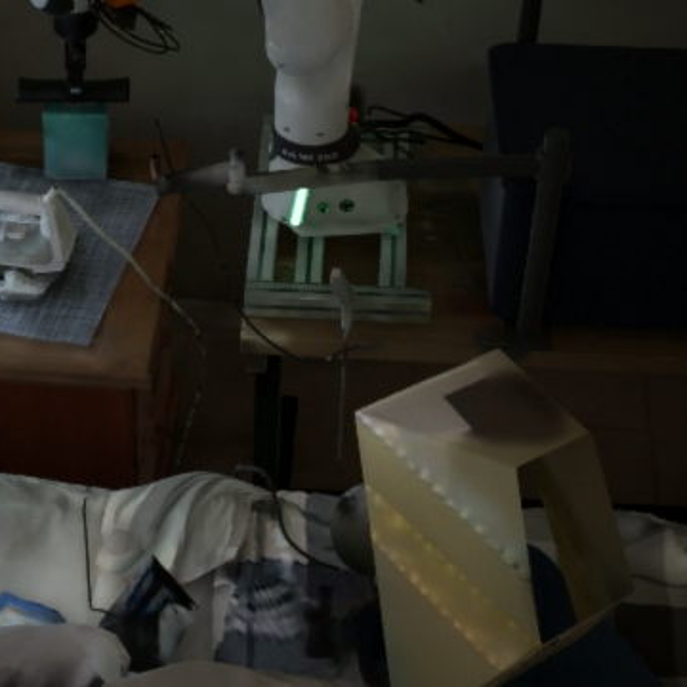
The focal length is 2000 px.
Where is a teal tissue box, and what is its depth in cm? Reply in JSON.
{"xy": [71, 136], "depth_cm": 336.7}
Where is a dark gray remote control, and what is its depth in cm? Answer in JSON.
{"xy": [109, 92], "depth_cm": 335.2}
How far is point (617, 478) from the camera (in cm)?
374.0
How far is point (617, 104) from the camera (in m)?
2.922
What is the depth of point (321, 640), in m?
2.555
